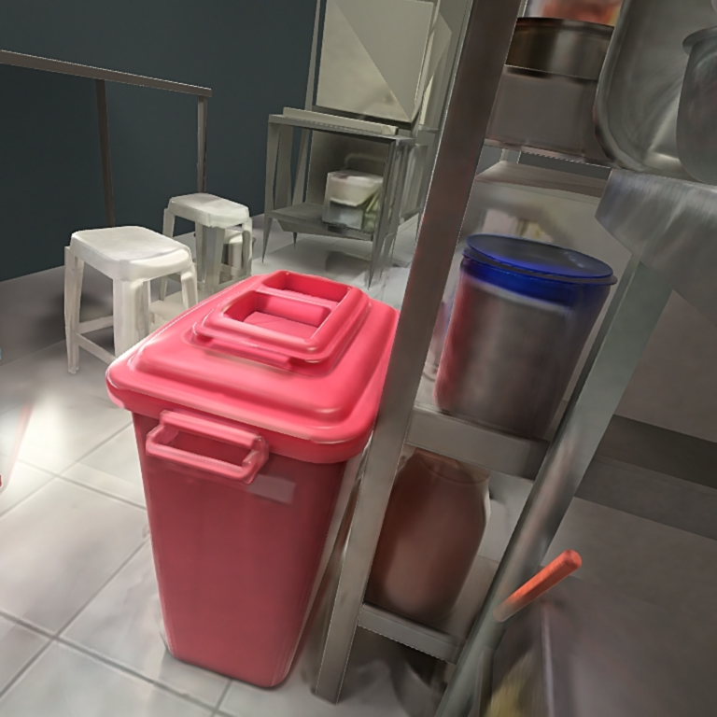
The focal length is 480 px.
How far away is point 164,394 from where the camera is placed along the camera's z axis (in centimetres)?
52.7

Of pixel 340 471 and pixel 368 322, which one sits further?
pixel 368 322

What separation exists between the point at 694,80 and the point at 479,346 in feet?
0.901

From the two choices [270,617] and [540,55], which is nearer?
[540,55]

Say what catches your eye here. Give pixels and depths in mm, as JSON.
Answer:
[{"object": "blue disc", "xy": [555, 261], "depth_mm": 491}, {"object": "white stool", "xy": [112, 249], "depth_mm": 1295}, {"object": "pink bin", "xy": [267, 547], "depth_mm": 621}]

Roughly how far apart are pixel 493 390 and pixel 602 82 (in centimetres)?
28.6

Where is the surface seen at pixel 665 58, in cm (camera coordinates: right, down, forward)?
(22.7, -22.2, 35.4)

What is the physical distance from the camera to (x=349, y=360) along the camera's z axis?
619 millimetres

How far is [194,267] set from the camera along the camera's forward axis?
4.663 feet

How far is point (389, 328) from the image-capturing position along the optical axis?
76.9cm

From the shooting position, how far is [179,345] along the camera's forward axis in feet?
1.875

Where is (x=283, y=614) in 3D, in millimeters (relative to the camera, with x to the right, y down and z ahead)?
(-106, 362, 677)

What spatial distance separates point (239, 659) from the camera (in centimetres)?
75.7

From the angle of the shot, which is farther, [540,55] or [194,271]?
[194,271]

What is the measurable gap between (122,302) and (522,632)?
121.8cm

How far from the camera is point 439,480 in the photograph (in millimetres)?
601

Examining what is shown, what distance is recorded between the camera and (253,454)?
48.7 centimetres

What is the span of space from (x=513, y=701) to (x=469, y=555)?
0.791 feet
